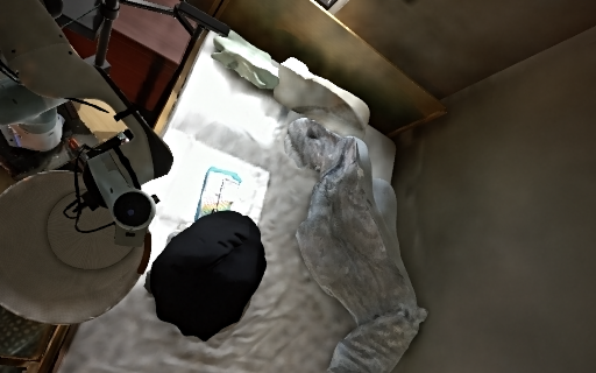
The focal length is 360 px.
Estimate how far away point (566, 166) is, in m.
1.617
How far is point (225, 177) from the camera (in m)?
1.742
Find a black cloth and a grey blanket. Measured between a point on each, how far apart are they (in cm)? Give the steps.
Black cloth: at (214, 275), depth ≈ 153.8 cm
Grey blanket: at (349, 266), depth ≈ 189.7 cm
Offset in the image plane ≈ 62.6 cm
Depth offset = 189.7 - 153.8 = 35.9 cm
Distance = √(offset in the image plane² + depth offset²) = √(62.6² + 35.9²) = 72.2 cm
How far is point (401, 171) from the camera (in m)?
2.515
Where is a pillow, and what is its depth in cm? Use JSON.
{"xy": [343, 113], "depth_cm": 214.1}
